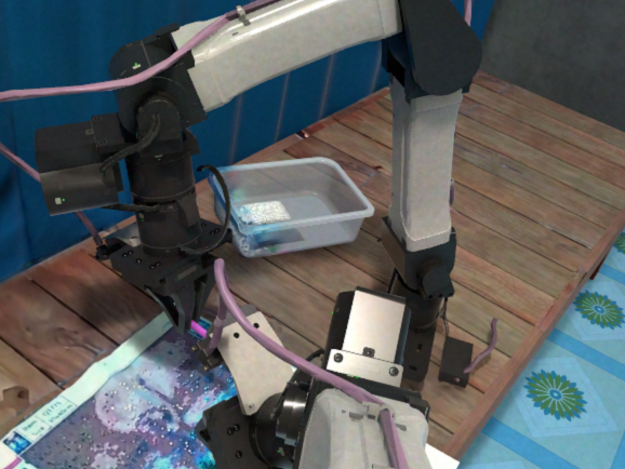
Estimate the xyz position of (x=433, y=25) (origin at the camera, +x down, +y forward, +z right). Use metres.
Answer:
(-0.172, 0.597, 0.099)

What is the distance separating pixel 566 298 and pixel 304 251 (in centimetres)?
38.5

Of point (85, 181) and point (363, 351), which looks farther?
point (85, 181)

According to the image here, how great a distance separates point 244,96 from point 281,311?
1.320ft

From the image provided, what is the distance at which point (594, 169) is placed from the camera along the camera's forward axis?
1.380 meters

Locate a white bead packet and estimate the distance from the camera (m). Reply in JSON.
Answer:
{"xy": [260, 213], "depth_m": 1.054}

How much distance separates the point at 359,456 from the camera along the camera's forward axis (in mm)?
288

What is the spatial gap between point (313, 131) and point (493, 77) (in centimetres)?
56.2

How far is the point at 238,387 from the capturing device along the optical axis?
550 mm

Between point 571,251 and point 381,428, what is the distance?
0.899 meters

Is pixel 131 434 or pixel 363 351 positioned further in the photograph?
pixel 131 434

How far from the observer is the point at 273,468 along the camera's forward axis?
562 millimetres

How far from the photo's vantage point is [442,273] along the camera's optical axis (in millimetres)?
802

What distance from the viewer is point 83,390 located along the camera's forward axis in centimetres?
77.2

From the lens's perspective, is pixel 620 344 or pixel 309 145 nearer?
pixel 309 145

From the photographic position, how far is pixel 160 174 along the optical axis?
623 mm

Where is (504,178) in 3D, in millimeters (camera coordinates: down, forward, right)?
(-99, 1289, 342)

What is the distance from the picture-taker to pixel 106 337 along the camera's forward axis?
2.747ft

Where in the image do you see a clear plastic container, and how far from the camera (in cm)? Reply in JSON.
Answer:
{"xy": [310, 189], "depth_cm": 113.7}
